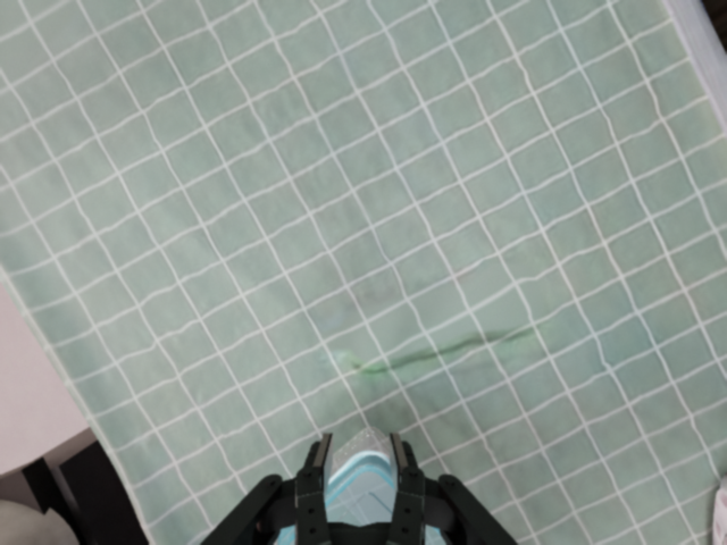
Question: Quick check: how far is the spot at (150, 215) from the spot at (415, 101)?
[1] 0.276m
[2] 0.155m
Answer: 1

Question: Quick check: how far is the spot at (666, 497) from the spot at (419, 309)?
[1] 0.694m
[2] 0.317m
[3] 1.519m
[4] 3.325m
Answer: 2

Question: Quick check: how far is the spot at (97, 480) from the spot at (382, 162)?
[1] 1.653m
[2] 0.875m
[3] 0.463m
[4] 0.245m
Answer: 3

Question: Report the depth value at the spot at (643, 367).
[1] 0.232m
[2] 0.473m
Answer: 1

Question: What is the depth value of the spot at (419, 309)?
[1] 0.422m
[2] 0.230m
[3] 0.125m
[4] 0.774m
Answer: 2

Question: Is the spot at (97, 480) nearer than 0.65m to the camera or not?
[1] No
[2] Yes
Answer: 2

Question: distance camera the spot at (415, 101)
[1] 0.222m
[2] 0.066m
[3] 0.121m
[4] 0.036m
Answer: 1

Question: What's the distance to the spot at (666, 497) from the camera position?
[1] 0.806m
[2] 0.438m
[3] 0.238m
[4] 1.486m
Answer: 3

